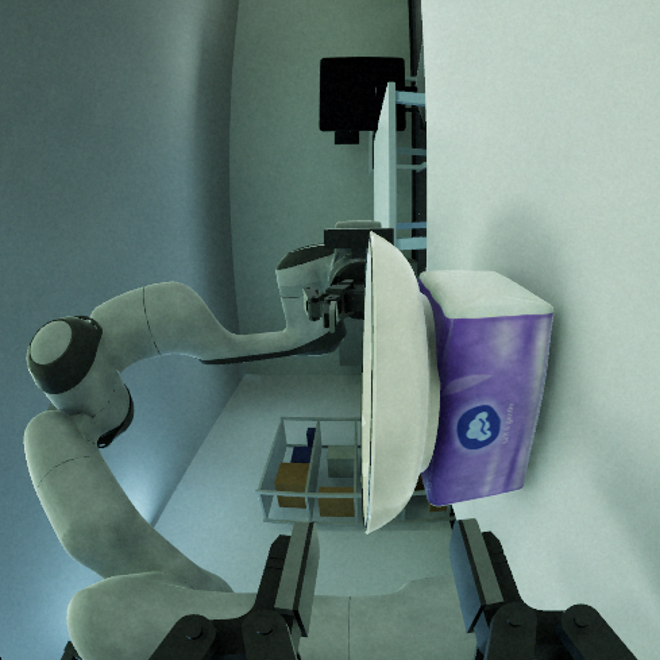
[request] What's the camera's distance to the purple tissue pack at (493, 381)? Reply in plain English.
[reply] Estimated at 15.5 centimeters.
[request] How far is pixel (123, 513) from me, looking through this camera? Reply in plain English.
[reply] Depth: 31.3 centimeters.
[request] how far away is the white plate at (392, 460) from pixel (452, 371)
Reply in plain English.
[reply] Just about 5.1 centimeters.
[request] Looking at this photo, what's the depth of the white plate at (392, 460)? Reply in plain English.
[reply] The depth is 13.3 centimeters.
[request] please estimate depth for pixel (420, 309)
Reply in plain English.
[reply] The depth is 15.6 centimeters.
